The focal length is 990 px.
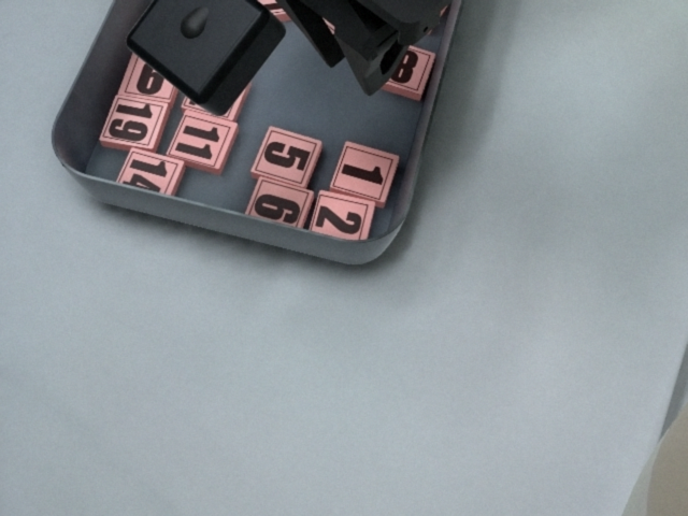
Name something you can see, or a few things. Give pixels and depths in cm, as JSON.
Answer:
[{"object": "pink number tile", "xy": [356, 178], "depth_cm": 51.9}]

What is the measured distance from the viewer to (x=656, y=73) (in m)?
0.570

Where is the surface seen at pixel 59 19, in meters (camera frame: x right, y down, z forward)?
(-0.166, -0.139, 0.575)

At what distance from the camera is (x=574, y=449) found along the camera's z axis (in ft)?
1.544

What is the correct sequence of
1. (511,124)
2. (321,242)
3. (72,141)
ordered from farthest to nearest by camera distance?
(511,124)
(72,141)
(321,242)

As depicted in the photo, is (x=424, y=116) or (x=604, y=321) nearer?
(x=604, y=321)

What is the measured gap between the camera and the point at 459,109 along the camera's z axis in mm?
555

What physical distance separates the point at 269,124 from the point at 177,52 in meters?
0.192

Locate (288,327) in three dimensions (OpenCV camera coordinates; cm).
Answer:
(-2.8, 3.5, 49.4)

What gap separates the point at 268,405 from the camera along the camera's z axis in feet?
1.561

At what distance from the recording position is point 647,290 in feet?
1.669

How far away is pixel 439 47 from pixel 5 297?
0.275 metres

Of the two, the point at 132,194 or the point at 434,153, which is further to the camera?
the point at 434,153

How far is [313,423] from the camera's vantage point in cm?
47.3

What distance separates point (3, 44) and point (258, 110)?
0.155 metres

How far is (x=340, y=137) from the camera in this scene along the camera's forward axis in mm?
538

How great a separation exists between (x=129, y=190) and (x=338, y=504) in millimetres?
181

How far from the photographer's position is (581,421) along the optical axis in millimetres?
477
